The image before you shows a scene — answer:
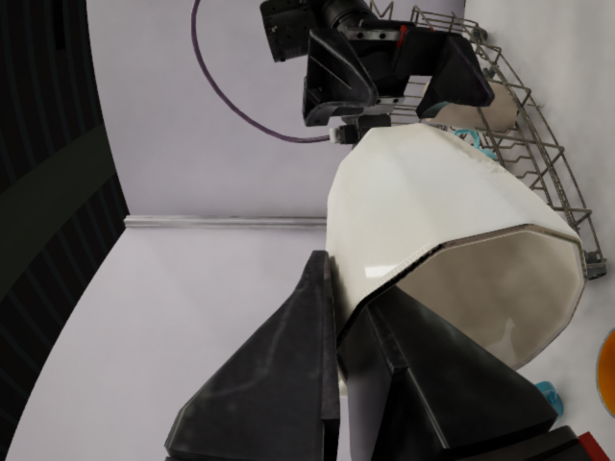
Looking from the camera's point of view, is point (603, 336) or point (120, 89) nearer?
point (603, 336)

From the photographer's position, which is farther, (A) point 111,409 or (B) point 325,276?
(A) point 111,409

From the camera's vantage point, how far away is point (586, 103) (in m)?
0.27

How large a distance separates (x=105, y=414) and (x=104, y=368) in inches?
4.29

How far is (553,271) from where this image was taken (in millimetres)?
83

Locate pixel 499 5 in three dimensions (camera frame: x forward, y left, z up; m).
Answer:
(0.401, -0.356, 0.418)

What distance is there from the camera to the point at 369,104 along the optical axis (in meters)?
0.18

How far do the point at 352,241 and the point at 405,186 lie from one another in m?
0.02

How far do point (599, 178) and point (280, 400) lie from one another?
0.43 m

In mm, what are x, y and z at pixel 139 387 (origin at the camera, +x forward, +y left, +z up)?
(496, 324, -303)

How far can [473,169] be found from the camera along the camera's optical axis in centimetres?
7.8

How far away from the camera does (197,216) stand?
0.92m

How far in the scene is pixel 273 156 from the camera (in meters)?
0.83

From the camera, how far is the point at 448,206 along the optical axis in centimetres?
6.7

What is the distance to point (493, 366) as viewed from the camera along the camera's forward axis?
45 mm

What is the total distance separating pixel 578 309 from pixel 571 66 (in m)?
0.33

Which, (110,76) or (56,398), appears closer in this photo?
(56,398)
